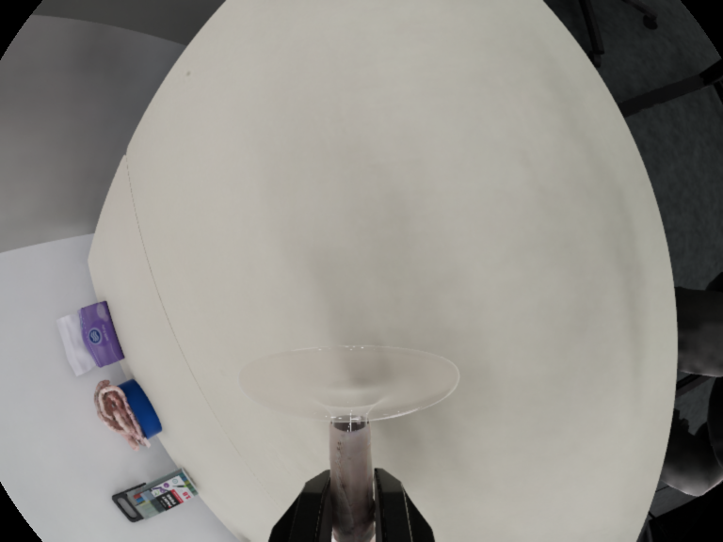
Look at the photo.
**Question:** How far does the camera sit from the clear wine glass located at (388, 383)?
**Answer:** Around 8.2 centimeters.

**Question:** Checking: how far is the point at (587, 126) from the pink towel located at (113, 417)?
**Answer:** Looks like 66.9 centimeters.

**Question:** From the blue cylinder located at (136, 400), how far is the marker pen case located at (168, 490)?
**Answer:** Around 21.4 centimeters.

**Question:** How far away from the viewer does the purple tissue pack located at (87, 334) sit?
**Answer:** The purple tissue pack located at (87, 334) sits about 34.8 centimeters away.

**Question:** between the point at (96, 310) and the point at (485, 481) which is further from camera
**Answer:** The point at (96, 310), it's more distant.

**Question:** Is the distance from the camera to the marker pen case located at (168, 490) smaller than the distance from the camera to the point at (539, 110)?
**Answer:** no

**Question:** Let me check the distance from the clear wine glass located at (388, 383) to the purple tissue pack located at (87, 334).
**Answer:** My estimate is 58.0 centimeters.

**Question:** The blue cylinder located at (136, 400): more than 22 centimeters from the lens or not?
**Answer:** yes

